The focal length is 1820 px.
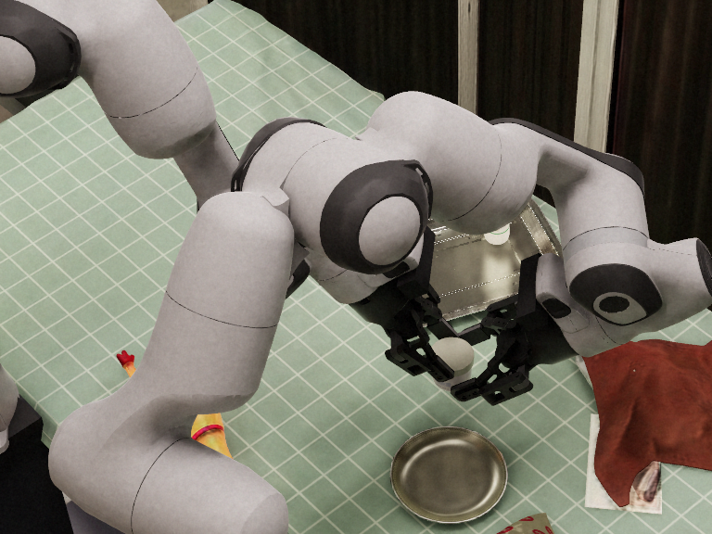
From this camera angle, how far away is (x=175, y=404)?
1.68 m

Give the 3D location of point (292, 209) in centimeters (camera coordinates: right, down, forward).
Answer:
(-5.9, -5.4, 168.3)

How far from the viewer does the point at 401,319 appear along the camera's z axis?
207.8 centimetres

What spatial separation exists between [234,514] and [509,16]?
1375 millimetres

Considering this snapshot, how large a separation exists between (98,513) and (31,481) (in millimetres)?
611

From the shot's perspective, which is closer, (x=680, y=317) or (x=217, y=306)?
(x=217, y=306)

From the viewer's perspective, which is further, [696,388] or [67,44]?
[696,388]

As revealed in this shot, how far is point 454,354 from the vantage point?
84.65 inches

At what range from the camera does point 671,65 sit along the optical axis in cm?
248.8

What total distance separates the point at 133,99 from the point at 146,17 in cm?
8.5

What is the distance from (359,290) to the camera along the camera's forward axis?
2025mm

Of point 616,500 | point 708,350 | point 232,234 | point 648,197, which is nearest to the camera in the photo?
point 232,234

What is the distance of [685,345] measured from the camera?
2287 millimetres

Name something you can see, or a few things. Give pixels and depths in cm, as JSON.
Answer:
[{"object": "white printed paper", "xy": [651, 498], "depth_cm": 213.6}]

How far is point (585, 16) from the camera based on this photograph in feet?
8.13

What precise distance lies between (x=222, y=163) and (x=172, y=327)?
40.5cm

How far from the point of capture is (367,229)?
5.355 ft

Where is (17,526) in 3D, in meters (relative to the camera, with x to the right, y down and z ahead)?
(-0.439, 0.335, 2.357)
